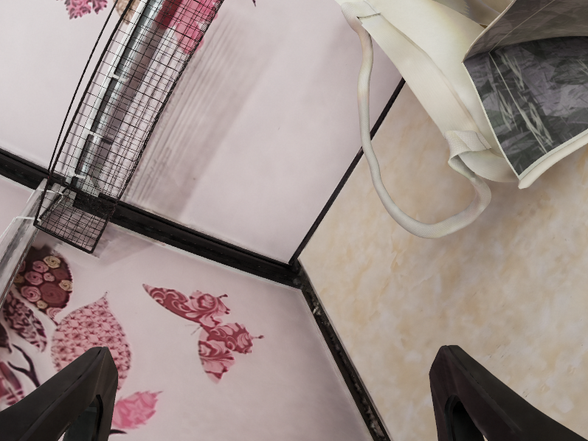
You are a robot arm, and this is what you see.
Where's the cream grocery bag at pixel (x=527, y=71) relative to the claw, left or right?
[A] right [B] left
[A]
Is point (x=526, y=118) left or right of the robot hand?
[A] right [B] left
[A]
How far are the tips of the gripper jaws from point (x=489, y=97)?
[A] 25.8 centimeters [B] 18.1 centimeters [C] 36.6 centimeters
[B]
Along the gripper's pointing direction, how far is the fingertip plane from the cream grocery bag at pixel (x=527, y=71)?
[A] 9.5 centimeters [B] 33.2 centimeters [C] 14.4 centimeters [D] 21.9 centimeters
[C]
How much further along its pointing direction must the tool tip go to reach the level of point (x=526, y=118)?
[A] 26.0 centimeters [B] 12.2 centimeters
[B]
